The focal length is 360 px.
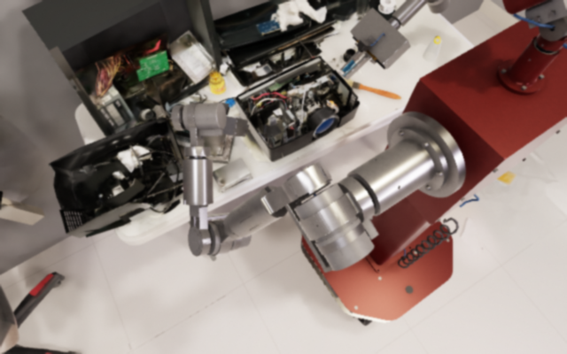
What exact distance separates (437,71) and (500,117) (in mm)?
118

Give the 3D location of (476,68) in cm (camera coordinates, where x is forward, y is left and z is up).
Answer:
(57.4, -30.7, 17.3)

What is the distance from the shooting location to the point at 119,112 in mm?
1072

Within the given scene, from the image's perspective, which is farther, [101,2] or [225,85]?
[225,85]

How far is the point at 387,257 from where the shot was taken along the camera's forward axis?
48.71 inches

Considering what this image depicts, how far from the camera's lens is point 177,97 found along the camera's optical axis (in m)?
1.176

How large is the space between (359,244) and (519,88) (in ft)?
1.117

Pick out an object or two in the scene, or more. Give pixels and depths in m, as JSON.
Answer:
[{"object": "silver drive", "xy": [238, 174], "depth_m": 1.053}, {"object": "long black strip", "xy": [285, 48], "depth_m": 1.213}, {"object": "black cover", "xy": [230, 35], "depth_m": 1.190}, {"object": "silver metal box", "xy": [188, 50], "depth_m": 1.188}]

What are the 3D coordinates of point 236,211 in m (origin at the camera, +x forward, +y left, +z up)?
(0.662, 0.086, -0.063)

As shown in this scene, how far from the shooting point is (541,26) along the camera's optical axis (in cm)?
45.9

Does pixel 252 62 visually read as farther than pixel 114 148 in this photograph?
Yes

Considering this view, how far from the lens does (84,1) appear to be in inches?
34.18

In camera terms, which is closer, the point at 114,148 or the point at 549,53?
the point at 549,53

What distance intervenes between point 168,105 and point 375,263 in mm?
927

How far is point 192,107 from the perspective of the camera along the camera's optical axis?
2.304 ft

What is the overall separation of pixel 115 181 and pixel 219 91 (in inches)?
16.98

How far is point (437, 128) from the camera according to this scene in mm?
537

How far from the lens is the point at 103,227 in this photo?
97.9 cm
